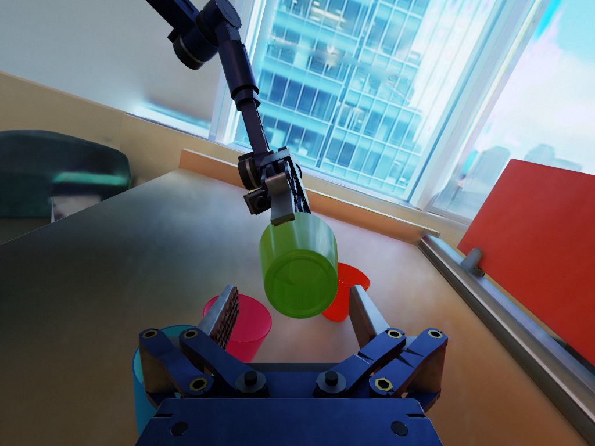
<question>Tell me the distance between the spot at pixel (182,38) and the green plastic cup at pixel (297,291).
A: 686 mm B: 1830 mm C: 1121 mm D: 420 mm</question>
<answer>A</answer>
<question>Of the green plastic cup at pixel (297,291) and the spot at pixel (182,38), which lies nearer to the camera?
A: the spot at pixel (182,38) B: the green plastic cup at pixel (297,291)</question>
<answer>B</answer>
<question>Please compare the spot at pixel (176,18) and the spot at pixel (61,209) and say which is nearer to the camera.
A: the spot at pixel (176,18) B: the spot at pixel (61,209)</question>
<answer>A</answer>
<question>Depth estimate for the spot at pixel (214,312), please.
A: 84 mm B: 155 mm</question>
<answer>B</answer>
